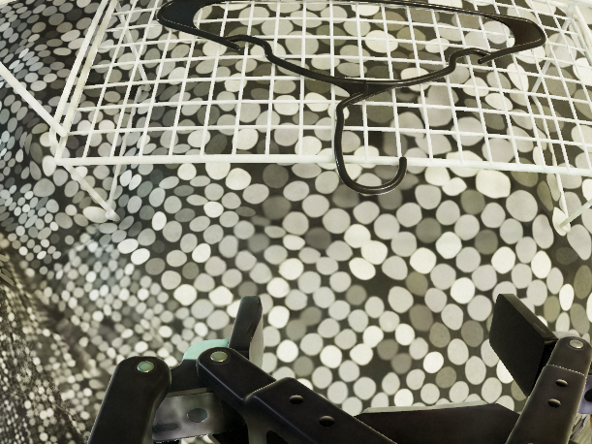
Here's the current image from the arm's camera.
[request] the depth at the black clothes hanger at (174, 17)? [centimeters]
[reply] Depth: 41.9 cm.
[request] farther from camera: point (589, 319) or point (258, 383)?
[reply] Point (589, 319), by depth.
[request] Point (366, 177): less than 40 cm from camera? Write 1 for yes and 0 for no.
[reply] 0
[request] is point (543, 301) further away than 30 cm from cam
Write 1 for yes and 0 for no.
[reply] 1
